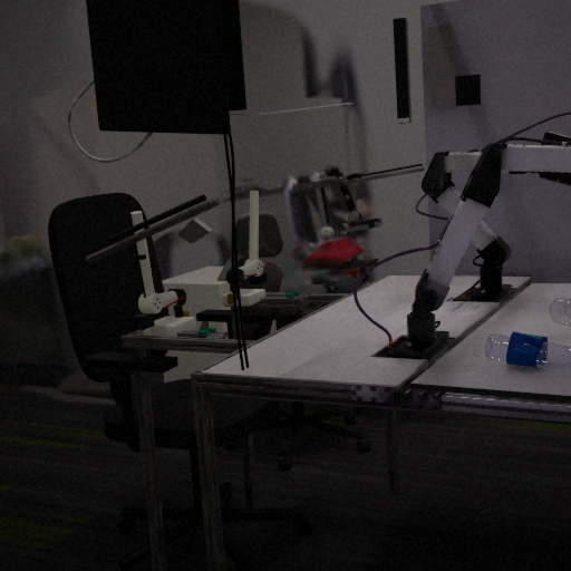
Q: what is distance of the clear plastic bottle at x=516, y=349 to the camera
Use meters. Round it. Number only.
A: 1.8
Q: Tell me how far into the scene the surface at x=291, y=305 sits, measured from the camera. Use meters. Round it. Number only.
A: 2.7
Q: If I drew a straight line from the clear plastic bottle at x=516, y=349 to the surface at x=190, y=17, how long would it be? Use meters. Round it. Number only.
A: 0.9
